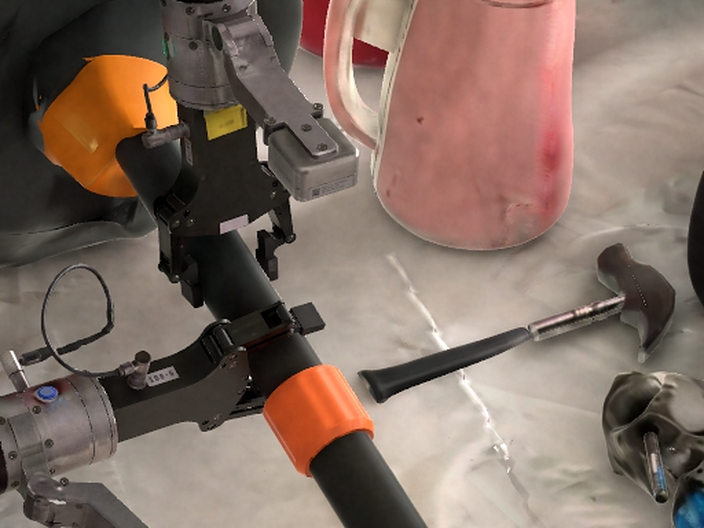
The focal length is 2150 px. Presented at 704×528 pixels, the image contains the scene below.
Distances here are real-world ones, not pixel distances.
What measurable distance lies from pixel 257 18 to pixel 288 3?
0.946 ft

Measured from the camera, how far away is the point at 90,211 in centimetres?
166.5

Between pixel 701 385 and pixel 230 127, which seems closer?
pixel 230 127

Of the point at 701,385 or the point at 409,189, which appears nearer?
the point at 701,385

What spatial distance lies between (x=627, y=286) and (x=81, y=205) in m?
0.427

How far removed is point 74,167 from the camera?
4.864 ft

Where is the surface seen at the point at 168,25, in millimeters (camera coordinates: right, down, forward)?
(-112, -145, 1309)

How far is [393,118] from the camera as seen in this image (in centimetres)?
170.3

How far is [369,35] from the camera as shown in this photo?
1676mm

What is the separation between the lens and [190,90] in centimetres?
132.4

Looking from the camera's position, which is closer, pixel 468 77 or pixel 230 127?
pixel 230 127

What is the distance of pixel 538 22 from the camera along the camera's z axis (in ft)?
5.309

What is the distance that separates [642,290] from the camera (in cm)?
166.8

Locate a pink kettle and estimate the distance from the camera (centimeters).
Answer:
[440, 114], 166.0 centimeters

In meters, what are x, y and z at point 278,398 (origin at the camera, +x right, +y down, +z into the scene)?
(-0.046, 0.084, 1.356)

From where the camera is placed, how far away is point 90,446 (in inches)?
51.50

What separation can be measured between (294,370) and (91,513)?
166 mm

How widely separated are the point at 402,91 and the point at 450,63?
0.187 ft
